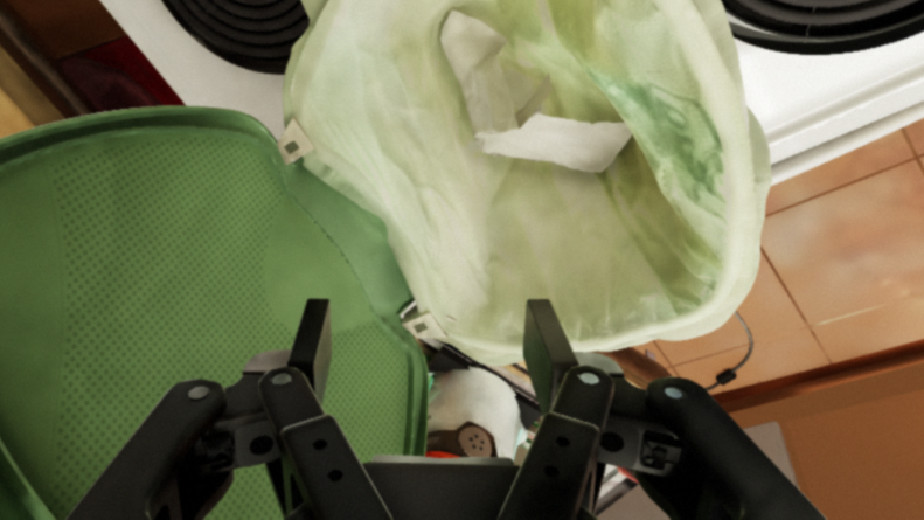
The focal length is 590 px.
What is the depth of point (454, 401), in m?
0.806
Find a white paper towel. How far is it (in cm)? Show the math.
Location: (470, 36)
Opposite edges: (449, 63), (600, 171)
Apparent size = √((600 - 449)² + (171 - 63)²) = 186 px
Physical size ≈ 13.6 cm
Depth = focal length × physical size / apparent size = 590 × 13.6 / 186 = 43.1 cm
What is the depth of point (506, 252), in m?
0.400
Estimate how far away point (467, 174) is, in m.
0.397
